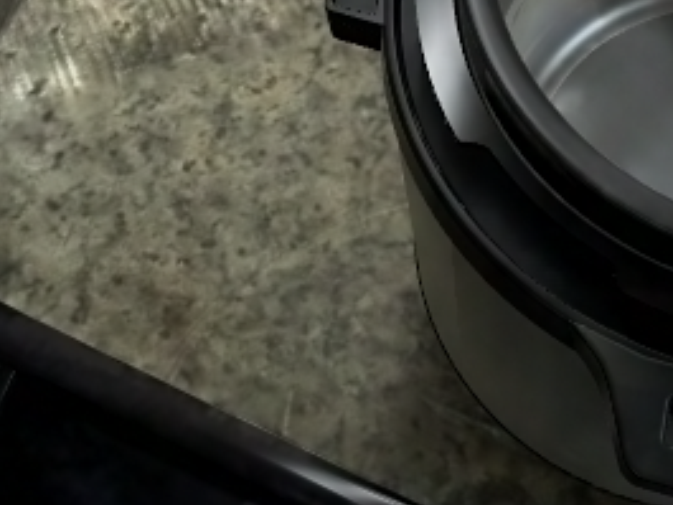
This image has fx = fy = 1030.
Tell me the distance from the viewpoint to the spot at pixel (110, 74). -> It's about 54.1 cm away.
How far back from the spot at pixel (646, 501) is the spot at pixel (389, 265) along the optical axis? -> Something like 10.6 cm.
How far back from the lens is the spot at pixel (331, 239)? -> The depth is 48.4 cm.
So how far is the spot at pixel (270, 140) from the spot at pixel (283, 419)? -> Just about 14.0 cm.
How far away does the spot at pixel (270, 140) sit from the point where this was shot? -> Estimated at 51.1 cm.
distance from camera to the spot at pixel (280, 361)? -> Approximately 46.4 cm.
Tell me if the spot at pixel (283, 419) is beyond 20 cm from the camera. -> Yep
